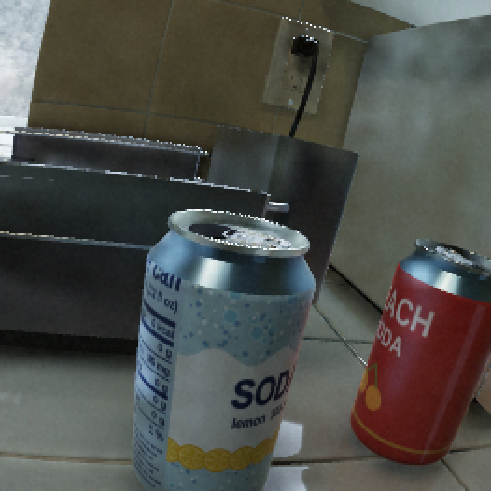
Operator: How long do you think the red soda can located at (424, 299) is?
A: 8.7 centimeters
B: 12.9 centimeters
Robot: B
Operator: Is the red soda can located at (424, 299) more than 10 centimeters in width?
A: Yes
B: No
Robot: B
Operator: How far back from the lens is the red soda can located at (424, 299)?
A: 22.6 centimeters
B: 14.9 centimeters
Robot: A
